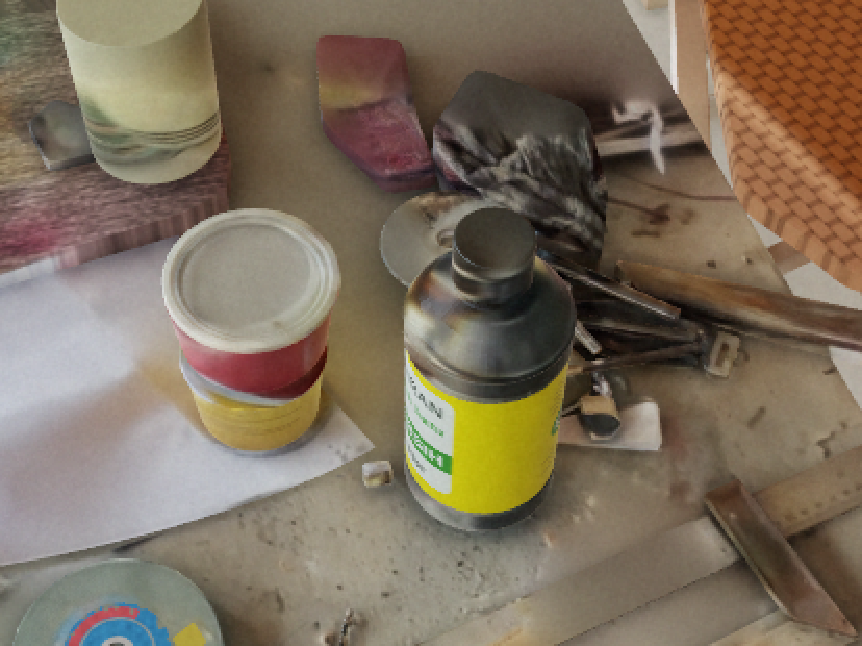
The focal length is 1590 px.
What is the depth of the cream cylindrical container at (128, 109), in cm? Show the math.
Real size: about 9.7 cm
Edge pixels: (75, 83), (212, 49)
Apparent size = sqrt((212 - 75)^2 + (83 - 49)^2) = 141 px
Distance from the camera = focal length * real size / apparent size = 1590 * 9.7 / 141 = 109.4 cm
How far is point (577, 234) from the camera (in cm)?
110.1
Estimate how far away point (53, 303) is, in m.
1.141
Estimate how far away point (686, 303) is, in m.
1.086
